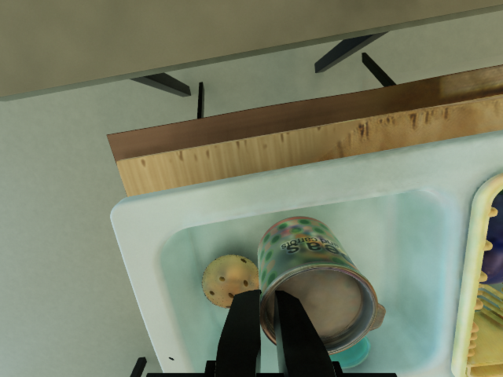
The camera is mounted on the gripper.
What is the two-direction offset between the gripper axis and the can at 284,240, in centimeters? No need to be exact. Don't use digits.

Right: one centimetre, up: three centimetres

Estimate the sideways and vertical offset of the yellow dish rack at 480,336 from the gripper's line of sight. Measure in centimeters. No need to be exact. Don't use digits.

Right: nineteen centimetres, down: eight centimetres

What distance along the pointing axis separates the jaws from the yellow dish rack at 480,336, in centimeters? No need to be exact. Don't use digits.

Five centimetres

